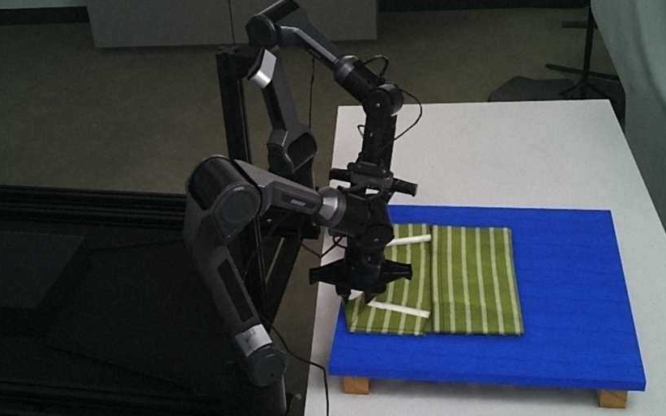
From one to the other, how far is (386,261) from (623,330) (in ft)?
1.30

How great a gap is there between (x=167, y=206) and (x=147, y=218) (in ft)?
0.26

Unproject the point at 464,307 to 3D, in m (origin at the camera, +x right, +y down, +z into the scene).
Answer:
(0.220, 0.166, 1.588)

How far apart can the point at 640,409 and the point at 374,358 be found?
42.3cm

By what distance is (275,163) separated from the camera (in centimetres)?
188.1

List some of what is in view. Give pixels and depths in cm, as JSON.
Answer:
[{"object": "board", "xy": [586, 324], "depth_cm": 154.9}]

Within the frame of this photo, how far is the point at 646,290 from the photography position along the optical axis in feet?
5.71

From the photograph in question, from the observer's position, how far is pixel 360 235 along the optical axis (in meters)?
1.37

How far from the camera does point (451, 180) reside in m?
2.10

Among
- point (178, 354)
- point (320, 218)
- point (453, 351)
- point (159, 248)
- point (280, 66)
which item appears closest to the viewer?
point (320, 218)

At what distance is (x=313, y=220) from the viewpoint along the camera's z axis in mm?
1333

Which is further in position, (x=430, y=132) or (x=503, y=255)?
(x=430, y=132)

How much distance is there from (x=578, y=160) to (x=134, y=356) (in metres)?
1.08

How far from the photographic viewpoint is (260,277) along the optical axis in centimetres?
168.1

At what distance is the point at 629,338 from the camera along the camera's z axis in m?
1.51

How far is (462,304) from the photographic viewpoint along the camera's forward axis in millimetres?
1594

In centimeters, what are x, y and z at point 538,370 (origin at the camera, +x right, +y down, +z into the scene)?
(31.6, 25.0, 146.4)

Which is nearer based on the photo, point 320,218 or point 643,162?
point 320,218
